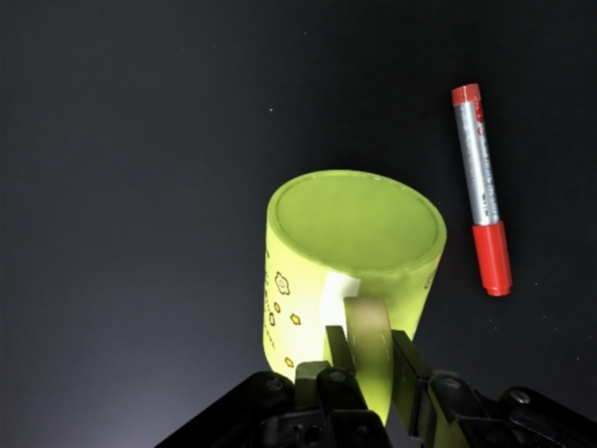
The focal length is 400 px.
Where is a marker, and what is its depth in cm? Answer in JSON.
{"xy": [486, 216], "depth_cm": 26.1}
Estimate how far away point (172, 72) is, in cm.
26.5
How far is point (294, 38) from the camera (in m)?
0.27
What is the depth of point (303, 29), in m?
0.26
